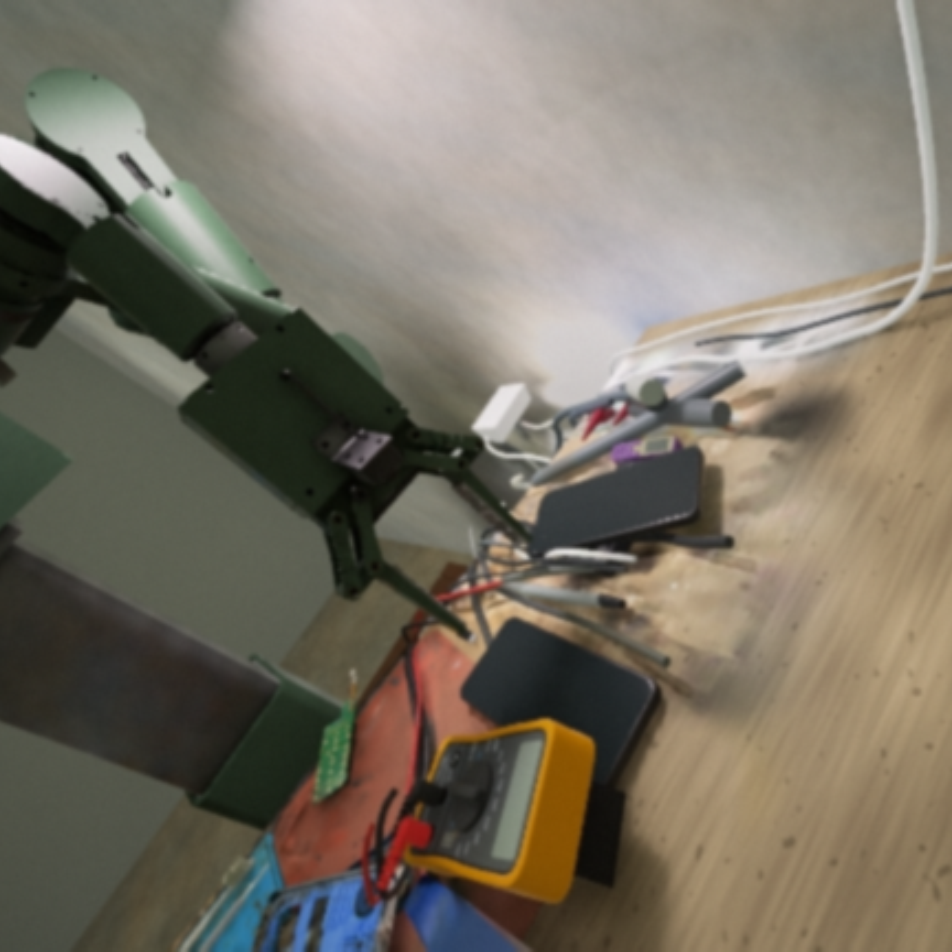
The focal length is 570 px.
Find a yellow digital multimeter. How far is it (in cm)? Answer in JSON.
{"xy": [521, 809], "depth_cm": 27.9}
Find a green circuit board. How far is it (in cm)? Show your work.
Location: (327, 772)
Edges: (328, 797), (354, 670)
Size in pixels = sqrt((354 - 328)^2 + (797 - 670)^2) = 130 px
True size ≈ 11.9 cm
Distance from the camera = focal length * true size / size in pixels = 570 * 11.9 / 130 = 52.2 cm
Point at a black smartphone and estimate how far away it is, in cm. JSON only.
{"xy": [668, 499], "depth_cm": 43.9}
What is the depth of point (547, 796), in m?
0.274
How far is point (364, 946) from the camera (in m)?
0.349
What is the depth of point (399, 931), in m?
0.359
